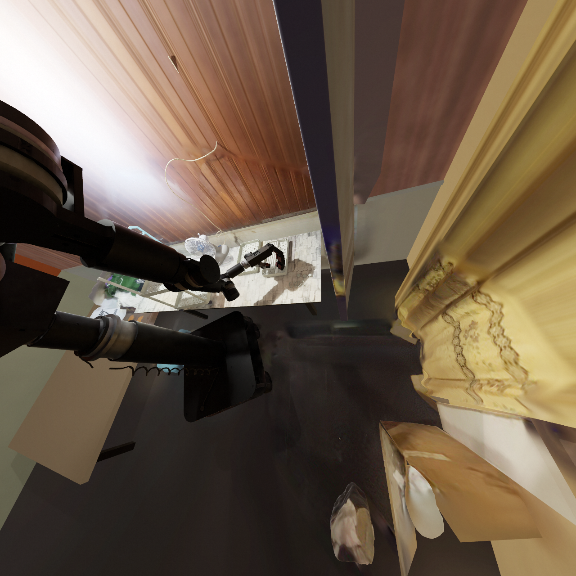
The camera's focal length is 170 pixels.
In this picture, how far from the camera is the white perforated tray at pixel 265,270? -> 106.5 centimetres
Estimate, in the real 3D scene, the distance from the white desk fan at pixel 197,248 to the white perforated tray at pixel 265,270. -> 46.3 centimetres
Quick sanity check: the white desk fan at pixel 197,248 more than 200 centimetres out from the camera? -> no
Tell me whether the spot at 284,271 is closer to the camera than the spot at 17,305. -> no
Say how far the spot at 204,383 is from the spot at 239,333. -> 38.1 centimetres
Tell me how far into the scene the spot at 133,276 sits, measured from the camera. -> 40.5 centimetres
